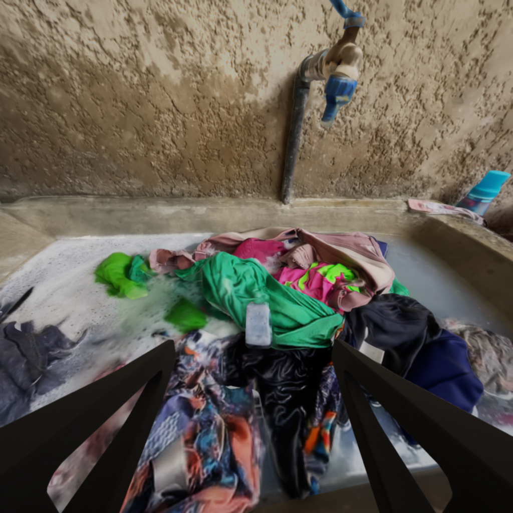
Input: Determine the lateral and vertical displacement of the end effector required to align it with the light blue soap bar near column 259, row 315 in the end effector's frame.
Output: The alignment correction needed for the light blue soap bar near column 259, row 315 in the end effector's frame is 0.3 centimeters right and 7.0 centimeters down.
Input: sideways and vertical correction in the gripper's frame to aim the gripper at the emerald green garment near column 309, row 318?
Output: Move the gripper 7.2 centimeters right and 7.7 centimeters down.
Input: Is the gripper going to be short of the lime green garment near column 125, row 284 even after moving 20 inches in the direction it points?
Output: No
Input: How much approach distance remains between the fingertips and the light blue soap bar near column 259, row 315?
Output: About 12.8 centimeters along the axis.
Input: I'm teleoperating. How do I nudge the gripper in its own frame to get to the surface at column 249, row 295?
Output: In the gripper's own frame, the offset from the fingertips to the surface at column 249, row 295 is 1.1 centimeters left, 6.2 centimeters down and 16.5 centimeters forward.
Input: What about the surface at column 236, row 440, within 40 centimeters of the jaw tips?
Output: Yes
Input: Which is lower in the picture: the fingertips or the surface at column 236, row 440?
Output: In the picture, the surface at column 236, row 440 appears lower than the fingertips.
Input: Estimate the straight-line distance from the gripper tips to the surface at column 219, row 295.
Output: It measures 17.6 centimeters.
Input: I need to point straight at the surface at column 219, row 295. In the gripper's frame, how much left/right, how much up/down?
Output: In the gripper's own frame, pointing the fingers straight at the surface at column 219, row 295 calls for a shift of 5.6 centimeters left and 5.7 centimeters down.
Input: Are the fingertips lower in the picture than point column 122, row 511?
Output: No.
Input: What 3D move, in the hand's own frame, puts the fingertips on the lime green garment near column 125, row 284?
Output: The TCP reaches the lime green garment near column 125, row 284 after a tool-frame translation of 24.3 centimeters left, 7.2 centimeters down and 22.2 centimeters forward.
